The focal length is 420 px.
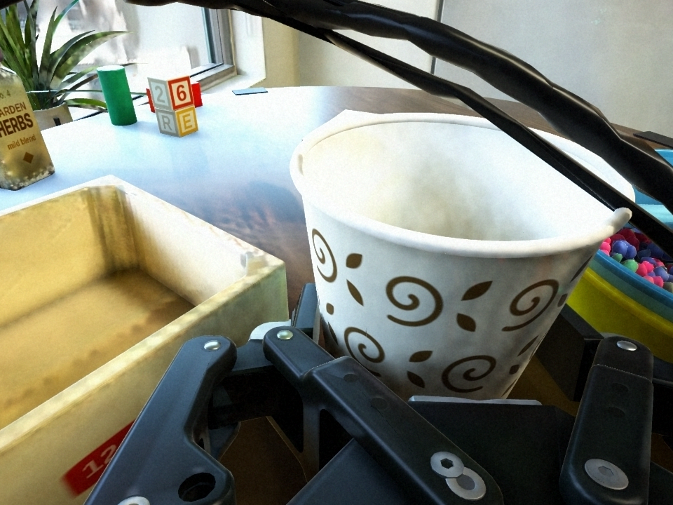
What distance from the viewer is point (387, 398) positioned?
8.4 centimetres

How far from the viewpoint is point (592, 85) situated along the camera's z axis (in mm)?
1537

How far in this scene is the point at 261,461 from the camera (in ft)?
0.529

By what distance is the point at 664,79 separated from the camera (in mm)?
1466

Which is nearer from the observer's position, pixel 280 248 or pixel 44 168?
pixel 280 248

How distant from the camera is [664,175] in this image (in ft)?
0.267

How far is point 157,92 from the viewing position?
435 millimetres

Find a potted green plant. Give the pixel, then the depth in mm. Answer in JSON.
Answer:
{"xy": [52, 76], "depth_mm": 764}

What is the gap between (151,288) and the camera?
0.234 metres

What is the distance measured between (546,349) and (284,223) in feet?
0.676

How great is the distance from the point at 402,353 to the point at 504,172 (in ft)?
0.259

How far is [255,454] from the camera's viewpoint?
16.4cm

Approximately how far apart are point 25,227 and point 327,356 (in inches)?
7.03

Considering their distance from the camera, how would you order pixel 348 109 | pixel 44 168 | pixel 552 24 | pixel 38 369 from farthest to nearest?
pixel 552 24
pixel 348 109
pixel 44 168
pixel 38 369

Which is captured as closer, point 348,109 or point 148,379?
point 148,379

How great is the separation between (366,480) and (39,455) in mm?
90

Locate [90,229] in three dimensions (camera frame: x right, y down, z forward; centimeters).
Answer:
(-13.2, -1.2, 22.6)

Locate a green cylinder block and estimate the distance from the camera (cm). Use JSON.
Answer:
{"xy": [125, 105], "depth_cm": 47.6}

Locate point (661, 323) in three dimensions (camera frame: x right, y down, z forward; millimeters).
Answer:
(102, 22, 133)
